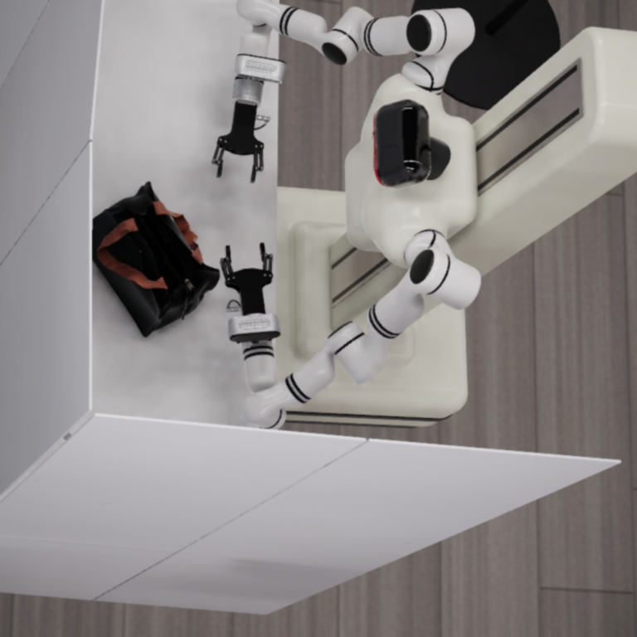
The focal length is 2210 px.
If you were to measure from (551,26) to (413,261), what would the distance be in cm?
183.0

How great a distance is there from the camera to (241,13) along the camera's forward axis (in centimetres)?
428.3

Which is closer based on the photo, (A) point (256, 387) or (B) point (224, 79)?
(A) point (256, 387)

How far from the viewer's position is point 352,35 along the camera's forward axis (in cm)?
418.9

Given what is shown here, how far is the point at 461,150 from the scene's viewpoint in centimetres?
403.8

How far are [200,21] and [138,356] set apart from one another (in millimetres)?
715

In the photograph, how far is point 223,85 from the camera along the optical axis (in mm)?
4456

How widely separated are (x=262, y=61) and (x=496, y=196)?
1.828 ft

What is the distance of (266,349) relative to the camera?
13.572 ft

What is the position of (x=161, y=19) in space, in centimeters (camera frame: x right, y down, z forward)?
(-31.7, -60.3, 444.9)

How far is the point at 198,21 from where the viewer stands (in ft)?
14.68

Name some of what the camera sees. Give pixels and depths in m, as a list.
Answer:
- black bag [137,246]: 4.139 m

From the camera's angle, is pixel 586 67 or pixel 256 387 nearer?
pixel 586 67

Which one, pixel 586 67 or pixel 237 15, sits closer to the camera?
pixel 586 67

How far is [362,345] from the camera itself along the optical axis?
4.02 metres

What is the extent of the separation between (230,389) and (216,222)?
0.34 metres

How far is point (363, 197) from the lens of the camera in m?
4.10

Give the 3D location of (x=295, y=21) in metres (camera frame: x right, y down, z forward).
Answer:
(-0.044, -0.571, 4.246)
